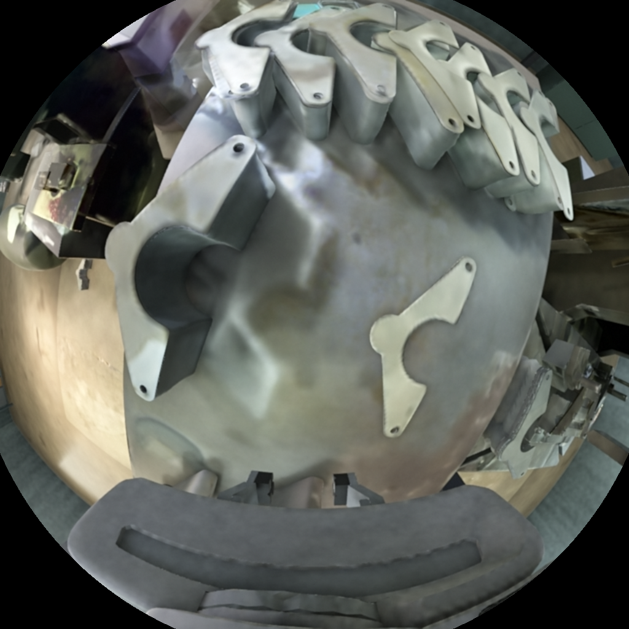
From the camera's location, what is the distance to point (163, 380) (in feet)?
0.493

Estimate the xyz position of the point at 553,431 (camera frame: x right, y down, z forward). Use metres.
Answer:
(0.388, 0.190, 0.208)

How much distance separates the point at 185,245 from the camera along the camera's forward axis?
0.168 m

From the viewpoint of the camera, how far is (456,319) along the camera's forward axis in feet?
0.656

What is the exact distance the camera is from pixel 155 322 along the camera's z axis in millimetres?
133

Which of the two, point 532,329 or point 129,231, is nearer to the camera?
point 129,231

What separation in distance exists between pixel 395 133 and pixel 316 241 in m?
0.141

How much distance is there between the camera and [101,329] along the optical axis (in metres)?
1.022

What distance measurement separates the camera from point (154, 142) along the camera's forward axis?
56.7cm

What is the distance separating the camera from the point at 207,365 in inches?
8.18

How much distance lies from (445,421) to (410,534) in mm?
194

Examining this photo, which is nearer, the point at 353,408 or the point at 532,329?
the point at 353,408

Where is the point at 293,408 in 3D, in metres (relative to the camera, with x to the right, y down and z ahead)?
(-0.020, 0.090, 0.214)

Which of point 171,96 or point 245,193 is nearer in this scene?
point 245,193

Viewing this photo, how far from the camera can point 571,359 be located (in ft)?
0.657

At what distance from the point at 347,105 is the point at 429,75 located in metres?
0.081

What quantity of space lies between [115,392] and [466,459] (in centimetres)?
174.6
